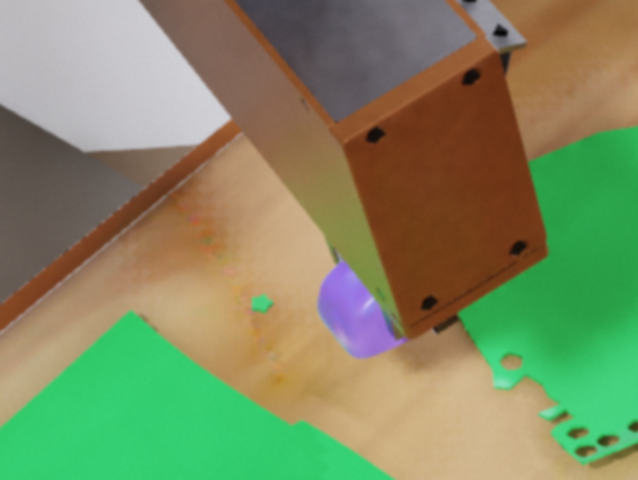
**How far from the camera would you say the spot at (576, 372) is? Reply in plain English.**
From the viewpoint of this photo, the spot at (576, 372) is 92.4 cm away.

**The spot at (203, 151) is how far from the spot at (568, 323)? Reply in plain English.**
The straight-line distance between the spot at (568, 323) and the spot at (203, 151) is 16.3 cm.

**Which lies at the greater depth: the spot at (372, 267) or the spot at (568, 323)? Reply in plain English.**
In this photo, of the spot at (372, 267) and the spot at (568, 323), the more distant one is the spot at (568, 323).

